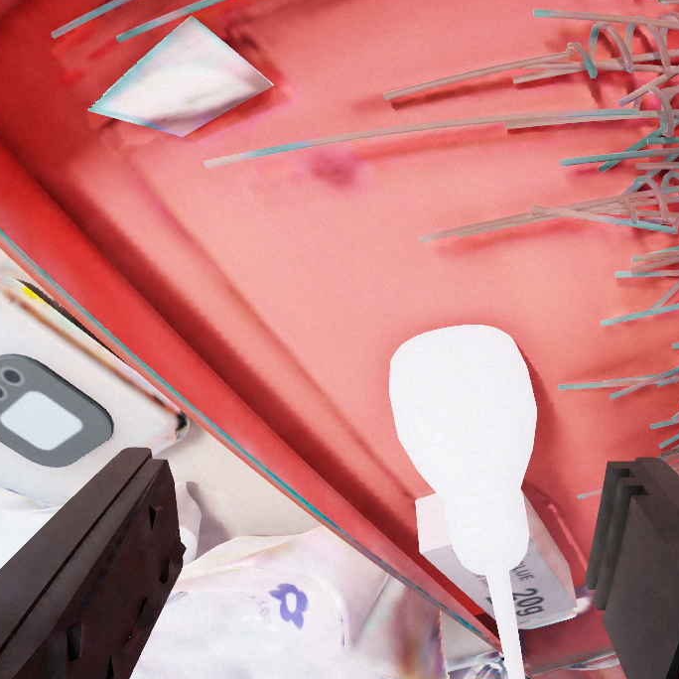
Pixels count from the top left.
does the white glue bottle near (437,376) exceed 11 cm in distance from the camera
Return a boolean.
true
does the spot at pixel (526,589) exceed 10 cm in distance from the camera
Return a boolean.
true
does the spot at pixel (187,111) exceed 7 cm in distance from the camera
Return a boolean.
true
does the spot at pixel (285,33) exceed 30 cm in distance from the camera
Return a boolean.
false
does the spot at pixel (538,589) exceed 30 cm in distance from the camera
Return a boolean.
false
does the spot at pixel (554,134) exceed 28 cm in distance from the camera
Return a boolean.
false
